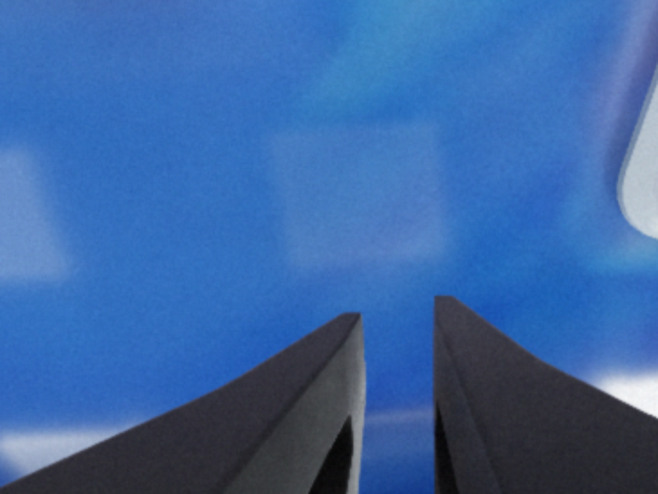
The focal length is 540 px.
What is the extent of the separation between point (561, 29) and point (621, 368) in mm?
94

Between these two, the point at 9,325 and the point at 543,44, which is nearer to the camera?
the point at 543,44

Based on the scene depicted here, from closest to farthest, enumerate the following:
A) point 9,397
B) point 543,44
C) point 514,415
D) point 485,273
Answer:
point 514,415 < point 543,44 < point 485,273 < point 9,397

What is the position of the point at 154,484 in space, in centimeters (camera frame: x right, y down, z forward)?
(-0.9, 1.2, 3.1)

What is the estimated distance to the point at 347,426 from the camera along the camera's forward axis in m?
0.068

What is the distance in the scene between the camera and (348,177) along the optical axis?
0.421 ft

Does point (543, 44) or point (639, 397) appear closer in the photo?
point (543, 44)

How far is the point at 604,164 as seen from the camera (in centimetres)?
12.3

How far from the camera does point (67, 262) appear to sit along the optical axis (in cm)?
14.0

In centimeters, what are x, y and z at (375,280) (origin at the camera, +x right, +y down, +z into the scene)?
(1.3, 0.8, 13.7)

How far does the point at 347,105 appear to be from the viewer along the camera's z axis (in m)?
0.123

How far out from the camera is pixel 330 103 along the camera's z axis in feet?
0.403

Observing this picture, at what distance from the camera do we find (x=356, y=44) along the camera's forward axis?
0.118 m

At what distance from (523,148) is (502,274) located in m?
0.033

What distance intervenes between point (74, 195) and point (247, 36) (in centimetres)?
5.4

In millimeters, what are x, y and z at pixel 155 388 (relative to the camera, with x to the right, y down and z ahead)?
(-43, 37, 152)

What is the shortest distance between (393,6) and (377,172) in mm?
36

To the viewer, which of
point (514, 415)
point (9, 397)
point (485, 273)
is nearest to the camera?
point (514, 415)

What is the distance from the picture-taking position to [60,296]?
144 mm

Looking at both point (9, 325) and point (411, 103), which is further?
point (9, 325)

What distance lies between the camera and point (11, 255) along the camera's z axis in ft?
0.461
